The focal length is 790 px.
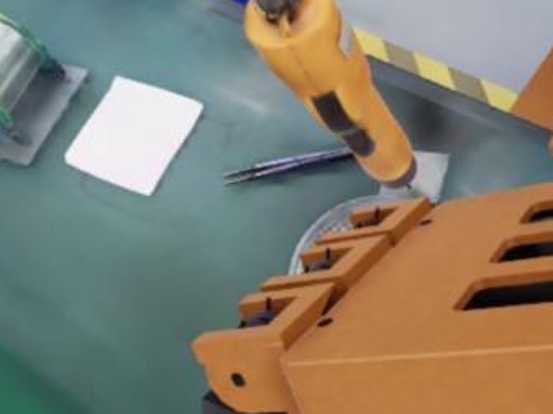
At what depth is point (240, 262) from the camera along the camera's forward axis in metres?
0.562

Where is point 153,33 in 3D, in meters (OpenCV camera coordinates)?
(-0.104, -0.148, 0.703)

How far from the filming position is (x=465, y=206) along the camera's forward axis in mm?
276

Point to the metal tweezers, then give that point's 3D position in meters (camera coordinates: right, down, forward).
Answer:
(320, 158), at (0.032, -0.034, 0.572)

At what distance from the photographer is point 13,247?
0.634m

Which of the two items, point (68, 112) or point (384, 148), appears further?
point (68, 112)

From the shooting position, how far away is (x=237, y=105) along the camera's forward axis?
0.634 m

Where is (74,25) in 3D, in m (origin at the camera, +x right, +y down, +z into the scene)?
(-0.178, -0.161, 0.739)

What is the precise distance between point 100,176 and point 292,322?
0.449 meters

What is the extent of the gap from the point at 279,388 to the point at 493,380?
68 mm

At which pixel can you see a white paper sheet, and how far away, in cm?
(123,150), 64.5 cm

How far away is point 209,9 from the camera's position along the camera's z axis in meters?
0.697

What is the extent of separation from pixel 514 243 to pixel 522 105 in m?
0.862

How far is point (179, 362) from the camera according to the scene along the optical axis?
0.538 meters

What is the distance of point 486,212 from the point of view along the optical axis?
26.0cm

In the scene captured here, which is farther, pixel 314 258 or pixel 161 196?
pixel 161 196

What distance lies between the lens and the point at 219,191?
0.598 meters

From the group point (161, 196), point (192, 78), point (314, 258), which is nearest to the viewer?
point (314, 258)

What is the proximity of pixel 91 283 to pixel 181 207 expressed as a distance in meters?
0.085
